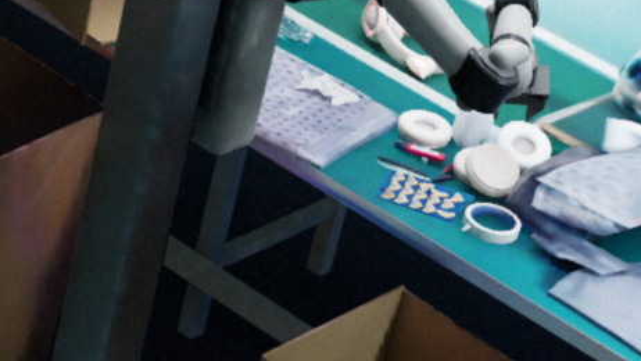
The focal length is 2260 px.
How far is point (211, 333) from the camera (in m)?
4.525
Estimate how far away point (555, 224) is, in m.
3.636
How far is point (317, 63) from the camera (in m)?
3.984
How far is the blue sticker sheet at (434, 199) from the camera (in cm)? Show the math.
Actual size ≈ 13.9 cm
Opposite edges: (383, 182), (463, 209)
Size in the image = √((463 − 383)² + (209 − 182)²) = 84 px
Distance = focal length × actual size / size in the image = 2260 × 13.9 / 84 = 374.0 cm
